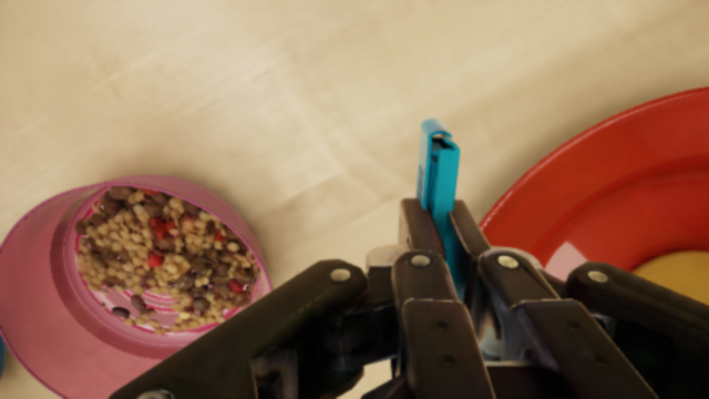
What distance is the blue clip located at (438,171) from the camera at?
A: 4 inches
B: 6 inches
B
How far from the camera would you say the mixed beans located at (174,262) is?
A: 15 inches
B: 7 inches
C: 11 inches
D: 21 inches
C
How far away does the spot at pixel (225,118) sit from the point where this was shot?
A: 10 inches
B: 3 inches
C: 5 inches
A
Of the spot at pixel (455,297) and the spot at pixel (561,121), which has the smaller depth?
A: the spot at pixel (455,297)
B: the spot at pixel (561,121)
A
closest to cam between the spot at pixel (126,165) and the spot at pixel (343,299)?
A: the spot at pixel (343,299)
B: the spot at pixel (126,165)
A
Could you check if the spot at pixel (381,41) is closer to the camera than 5 inches?
A: Yes
B: No
B
